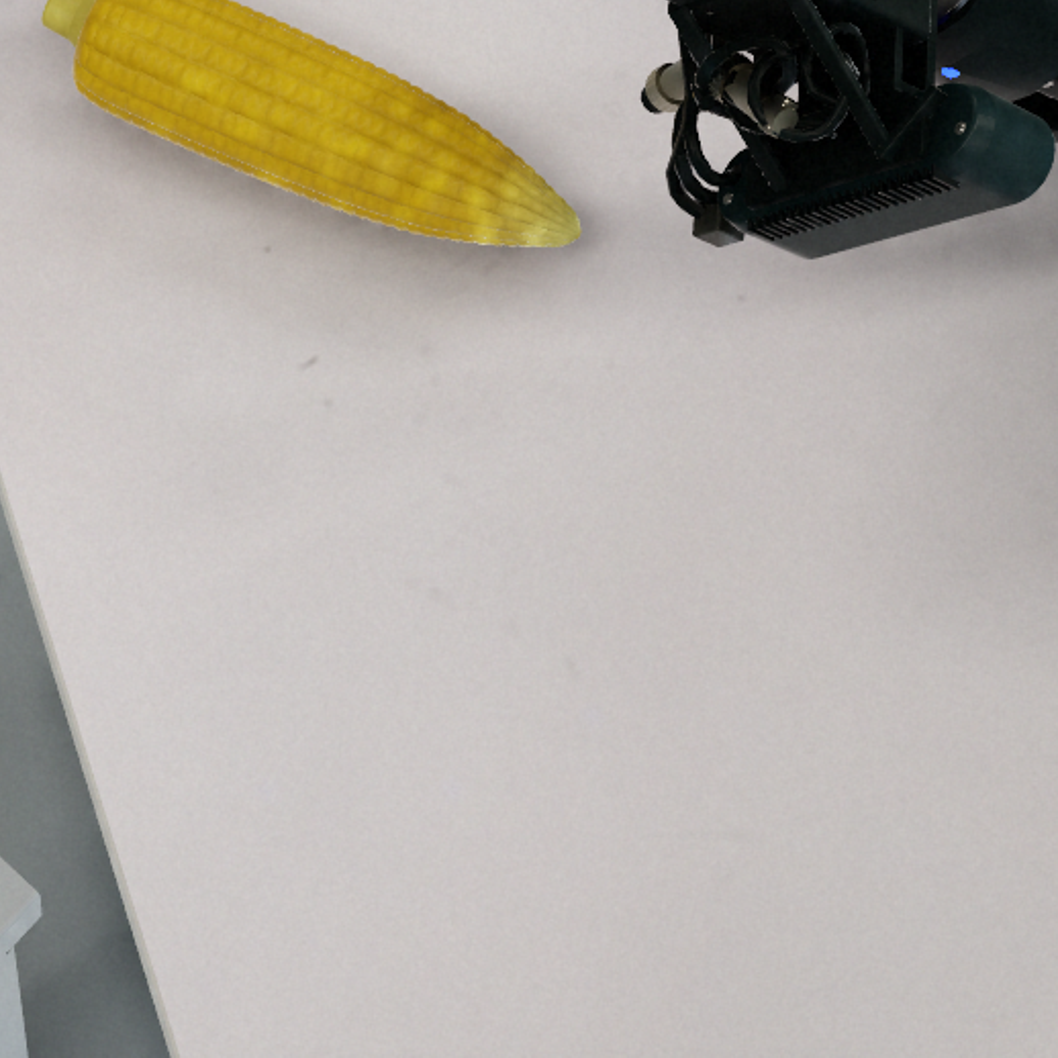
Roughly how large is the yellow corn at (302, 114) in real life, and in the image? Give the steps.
Actual size ≈ 19.5 cm
Edges: (47, 4), (579, 234)
Apparent size = √((579 - 47)² + (234 - 4)²) = 580 px
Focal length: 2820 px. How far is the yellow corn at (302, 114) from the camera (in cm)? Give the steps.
Distance = focal length · actual size / apparent size = 2820 · 19.5 / 580 = 94.8 cm
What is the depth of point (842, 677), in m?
0.908
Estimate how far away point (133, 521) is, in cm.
92.3
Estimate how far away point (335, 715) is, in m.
0.899
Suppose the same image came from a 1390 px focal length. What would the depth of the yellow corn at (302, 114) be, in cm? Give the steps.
Distance = focal length · actual size / apparent size = 1390 · 19.5 / 580 = 46.7 cm
